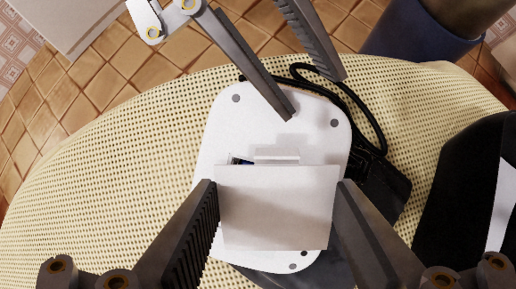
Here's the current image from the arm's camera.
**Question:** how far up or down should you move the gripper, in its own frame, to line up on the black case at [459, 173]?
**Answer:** It's 1.6 centimeters down in the gripper's frame.

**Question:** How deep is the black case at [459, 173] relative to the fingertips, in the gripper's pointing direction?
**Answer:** About 5.6 centimeters along the axis.

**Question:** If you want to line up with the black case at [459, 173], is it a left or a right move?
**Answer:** right

